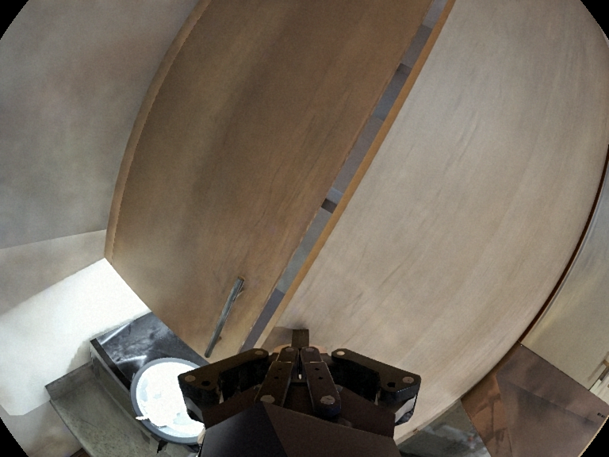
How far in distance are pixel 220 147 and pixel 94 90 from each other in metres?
0.292

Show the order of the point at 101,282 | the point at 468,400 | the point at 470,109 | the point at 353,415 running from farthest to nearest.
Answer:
1. the point at 101,282
2. the point at 468,400
3. the point at 470,109
4. the point at 353,415

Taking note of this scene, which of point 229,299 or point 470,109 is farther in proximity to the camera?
point 229,299

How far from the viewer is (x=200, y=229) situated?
0.394 m

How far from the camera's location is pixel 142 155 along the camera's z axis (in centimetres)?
41.6

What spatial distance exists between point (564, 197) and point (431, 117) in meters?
0.250

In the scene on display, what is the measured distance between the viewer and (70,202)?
14.02 inches

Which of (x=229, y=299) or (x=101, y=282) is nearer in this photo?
(x=229, y=299)

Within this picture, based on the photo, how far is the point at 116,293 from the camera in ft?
2.024

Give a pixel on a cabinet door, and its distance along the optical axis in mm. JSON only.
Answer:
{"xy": [243, 97], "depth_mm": 340}

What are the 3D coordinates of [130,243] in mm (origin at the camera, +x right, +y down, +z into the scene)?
(-392, 33, 460)

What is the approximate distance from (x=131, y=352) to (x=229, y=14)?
3.084 ft

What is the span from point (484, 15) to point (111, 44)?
53.8 centimetres

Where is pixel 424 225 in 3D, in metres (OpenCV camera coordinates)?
(0.089, -0.002, 0.168)

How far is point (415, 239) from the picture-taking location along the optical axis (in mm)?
171

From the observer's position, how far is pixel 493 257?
0.192m

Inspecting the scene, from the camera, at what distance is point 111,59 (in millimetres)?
277

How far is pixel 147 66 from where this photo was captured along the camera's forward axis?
0.358 metres
